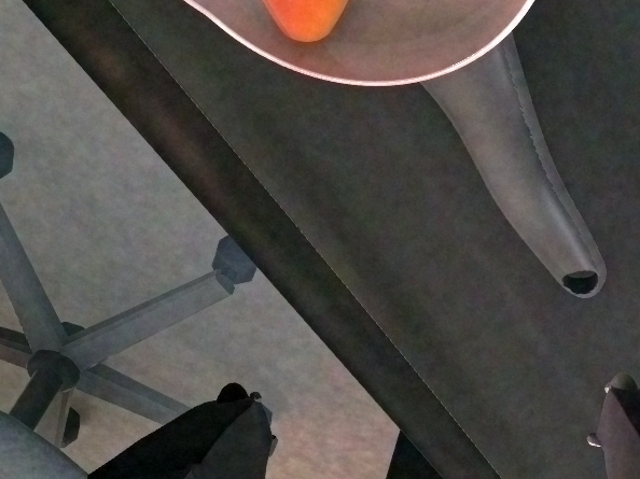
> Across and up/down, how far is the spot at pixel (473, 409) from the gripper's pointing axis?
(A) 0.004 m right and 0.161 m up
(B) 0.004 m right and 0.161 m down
B
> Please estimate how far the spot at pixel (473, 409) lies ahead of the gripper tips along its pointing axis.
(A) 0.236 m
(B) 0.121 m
A
